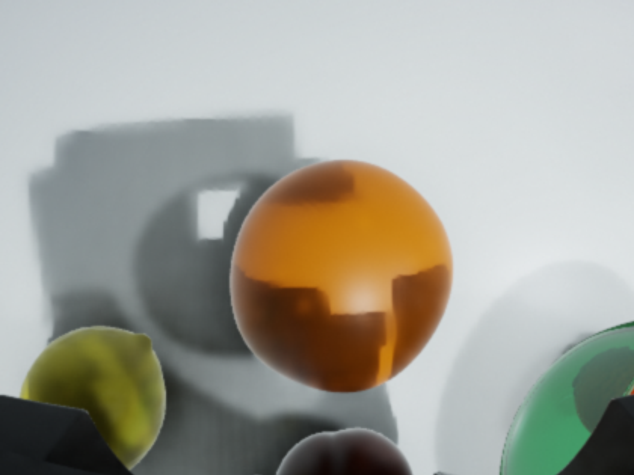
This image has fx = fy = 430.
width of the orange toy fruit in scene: 0.063 m
